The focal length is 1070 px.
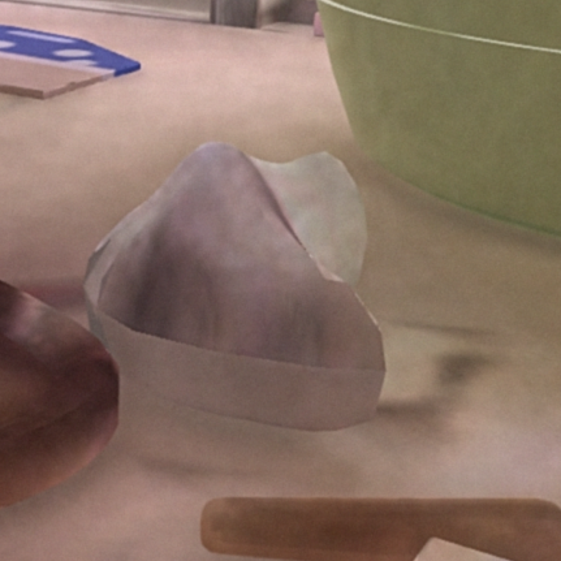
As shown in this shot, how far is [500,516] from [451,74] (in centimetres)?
18.2

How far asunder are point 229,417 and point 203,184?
0.050 metres

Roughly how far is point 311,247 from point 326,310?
0.113 feet

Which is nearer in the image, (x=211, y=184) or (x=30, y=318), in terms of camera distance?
(x=211, y=184)

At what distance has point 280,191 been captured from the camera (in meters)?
0.234

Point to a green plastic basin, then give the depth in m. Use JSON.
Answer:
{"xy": [555, 60], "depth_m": 0.302}

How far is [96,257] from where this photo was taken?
0.778 ft

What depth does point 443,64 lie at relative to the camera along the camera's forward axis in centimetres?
33.0

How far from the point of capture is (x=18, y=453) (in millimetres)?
189

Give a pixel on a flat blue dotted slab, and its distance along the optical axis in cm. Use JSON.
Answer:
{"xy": [12, 48], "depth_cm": 59.0}

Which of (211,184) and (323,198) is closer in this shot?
(211,184)

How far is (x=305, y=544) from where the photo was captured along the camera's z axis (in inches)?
7.04

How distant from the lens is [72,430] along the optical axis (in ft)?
0.649

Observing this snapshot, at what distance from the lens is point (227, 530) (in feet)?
0.586

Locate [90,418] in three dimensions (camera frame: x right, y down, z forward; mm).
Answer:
(-36, 26, 202)

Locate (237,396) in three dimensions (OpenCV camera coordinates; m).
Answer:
(-0.009, 0.023, 0.218)

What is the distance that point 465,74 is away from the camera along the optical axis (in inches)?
12.80

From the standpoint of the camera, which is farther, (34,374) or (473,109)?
(473,109)

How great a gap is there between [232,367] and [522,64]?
147 mm
